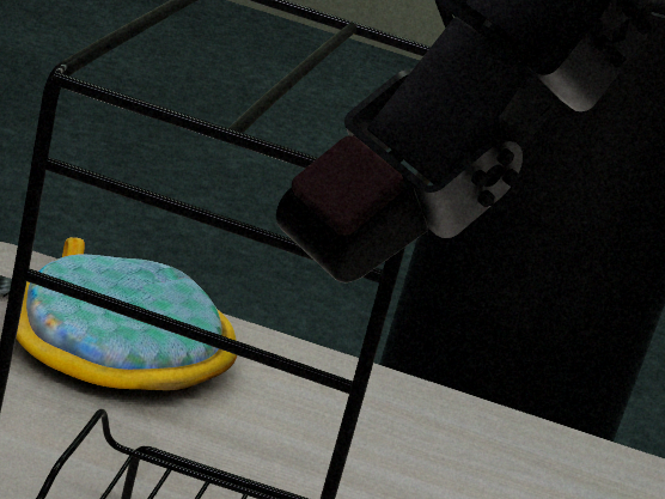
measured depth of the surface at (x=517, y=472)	83.9 centimetres
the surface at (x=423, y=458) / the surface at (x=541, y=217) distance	19.6 centimetres
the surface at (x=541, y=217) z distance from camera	95.2 centimetres
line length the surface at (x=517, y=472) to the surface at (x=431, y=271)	20.8 centimetres
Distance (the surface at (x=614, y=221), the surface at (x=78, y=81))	56.6 centimetres
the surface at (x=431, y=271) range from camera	101.5 centimetres
